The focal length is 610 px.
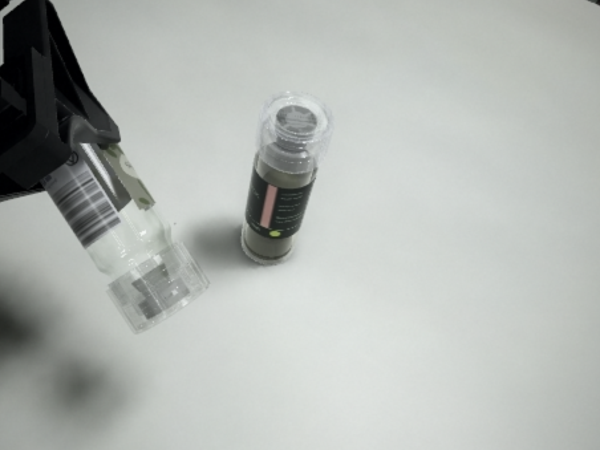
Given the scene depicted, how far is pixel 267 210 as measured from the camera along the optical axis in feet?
1.356

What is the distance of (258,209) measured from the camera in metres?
0.418

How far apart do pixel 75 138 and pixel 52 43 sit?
0.129ft

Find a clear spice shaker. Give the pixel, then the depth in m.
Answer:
(163, 279), 0.291 m

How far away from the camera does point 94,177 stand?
11.30 inches

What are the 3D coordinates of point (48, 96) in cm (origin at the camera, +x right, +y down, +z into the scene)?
(-8.6, -4.4, 20.3)

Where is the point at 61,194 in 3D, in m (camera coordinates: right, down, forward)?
(-0.115, -0.015, 0.289)

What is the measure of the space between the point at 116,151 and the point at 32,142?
0.114 meters

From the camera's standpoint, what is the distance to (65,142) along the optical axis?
0.648 feet

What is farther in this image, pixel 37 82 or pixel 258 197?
pixel 258 197

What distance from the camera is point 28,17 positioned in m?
0.241

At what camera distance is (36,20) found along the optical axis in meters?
0.236

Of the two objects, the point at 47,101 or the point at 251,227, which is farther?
the point at 251,227

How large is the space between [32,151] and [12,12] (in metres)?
0.097

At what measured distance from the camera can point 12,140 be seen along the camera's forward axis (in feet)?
0.612

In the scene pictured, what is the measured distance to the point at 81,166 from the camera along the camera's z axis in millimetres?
286

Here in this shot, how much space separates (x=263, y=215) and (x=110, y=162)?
14.5 centimetres

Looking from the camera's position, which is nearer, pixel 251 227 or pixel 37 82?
pixel 37 82
